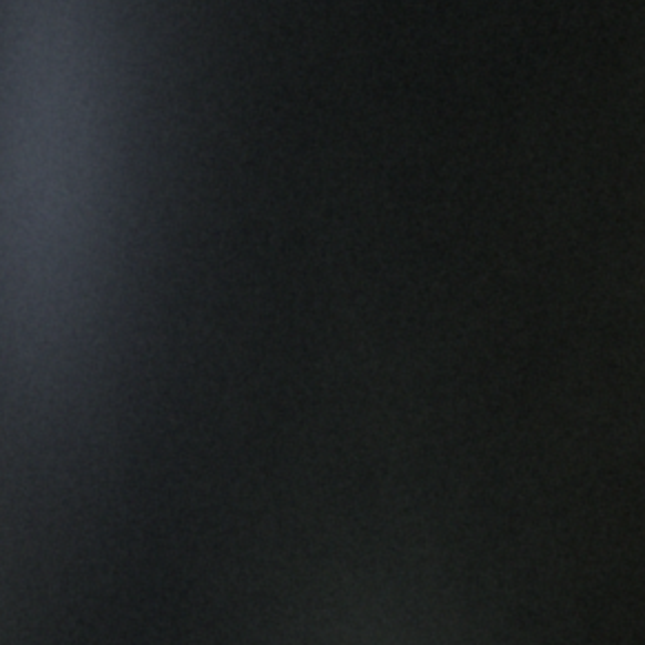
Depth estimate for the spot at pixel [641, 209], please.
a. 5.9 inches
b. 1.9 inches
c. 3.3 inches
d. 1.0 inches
b
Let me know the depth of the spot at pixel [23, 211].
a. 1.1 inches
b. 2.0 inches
b
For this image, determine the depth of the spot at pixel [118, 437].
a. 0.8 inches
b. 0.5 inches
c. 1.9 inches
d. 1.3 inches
c
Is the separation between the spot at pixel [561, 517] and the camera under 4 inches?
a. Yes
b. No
a
